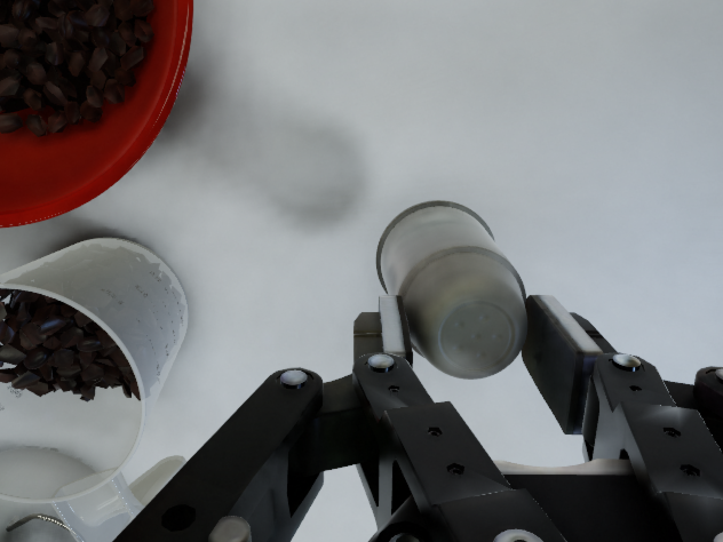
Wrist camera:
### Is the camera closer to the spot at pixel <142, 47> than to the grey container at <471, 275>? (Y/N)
N

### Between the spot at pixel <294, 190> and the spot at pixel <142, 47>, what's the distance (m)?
0.085

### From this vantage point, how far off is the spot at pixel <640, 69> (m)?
0.247

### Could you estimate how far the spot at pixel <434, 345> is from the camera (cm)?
15.0

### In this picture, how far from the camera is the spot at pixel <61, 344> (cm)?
23.1

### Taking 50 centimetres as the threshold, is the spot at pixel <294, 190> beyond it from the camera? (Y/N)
N

